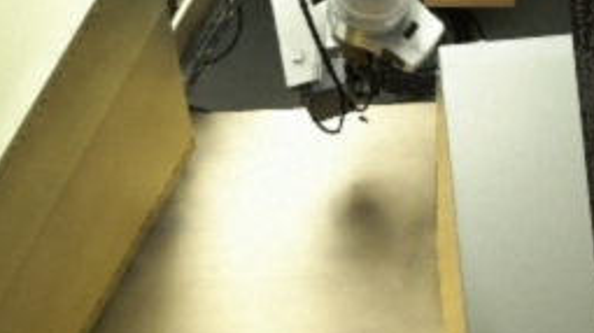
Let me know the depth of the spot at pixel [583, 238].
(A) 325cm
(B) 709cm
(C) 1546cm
A
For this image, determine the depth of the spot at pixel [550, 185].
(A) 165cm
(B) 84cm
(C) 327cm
C
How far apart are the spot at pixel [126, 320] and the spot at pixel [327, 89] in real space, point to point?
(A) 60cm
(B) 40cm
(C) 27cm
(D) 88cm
B
